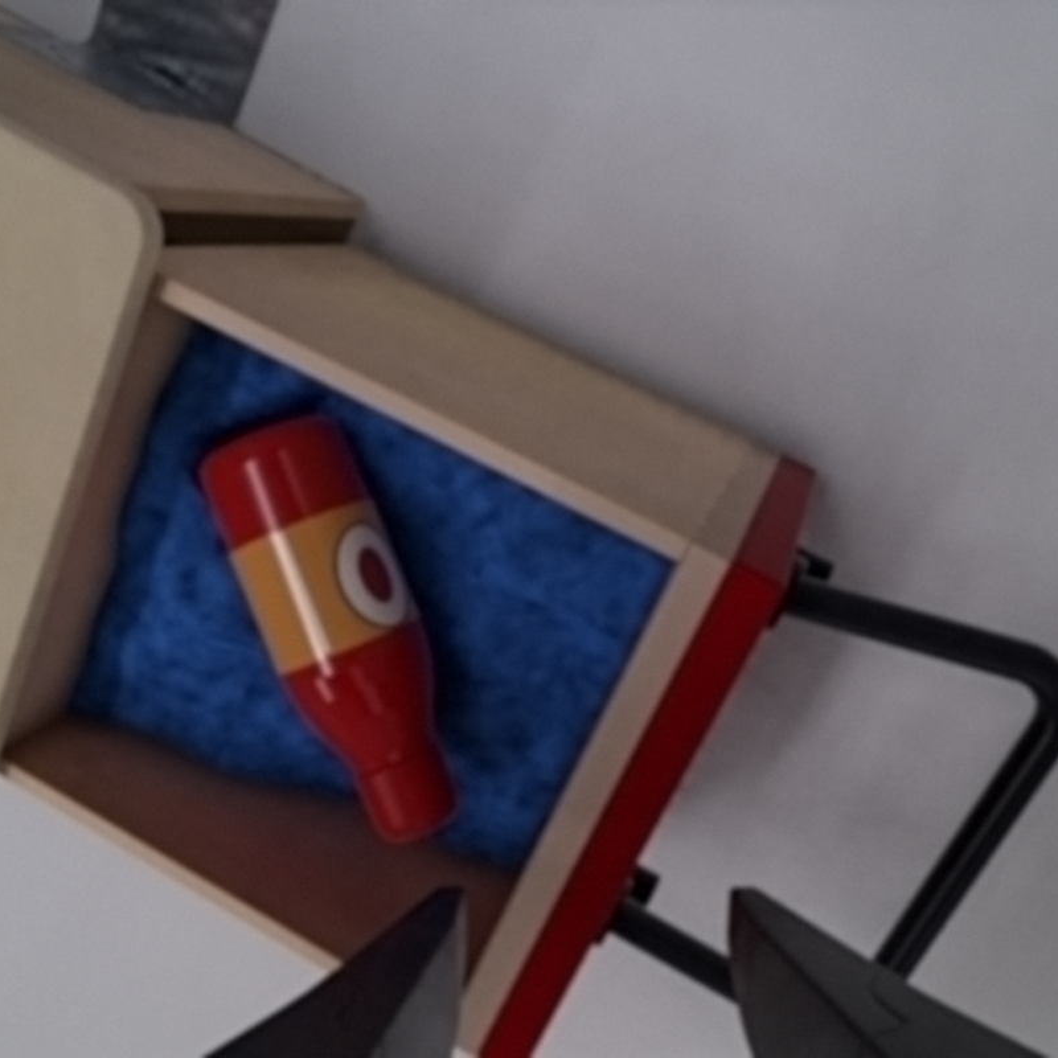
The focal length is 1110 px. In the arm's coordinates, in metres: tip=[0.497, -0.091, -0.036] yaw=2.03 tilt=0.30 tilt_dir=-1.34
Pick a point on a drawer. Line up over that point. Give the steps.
Drawer: pixel (524, 931)
Spot straight below the gripper: (620, 848)
Gap right in the picture ≈ -0.016 m
Gap up in the picture ≈ -0.020 m
Picture right, in the arm's axes = (cos(yaw), sin(yaw)) = (cos(2.03), sin(2.03)) = (-0.443, 0.896)
Picture up, in the arm's axes = (-sin(yaw), cos(yaw)) = (-0.896, -0.443)
Move = gap right * picture right + gap up * picture up = -0.016 * (-0.443, 0.896) + (-0.020) * (-0.896, -0.443) = (0.025, -0.005) m
New position = tip + move = (0.497, -0.091) + (0.025, -0.005) = (0.522, -0.096) m
Length of the move = sqrt(0.025^2 + (-0.005)^2) = 0.025 m
Already lined up (within 0.02 m)? 0.025 >= 0.02, so no
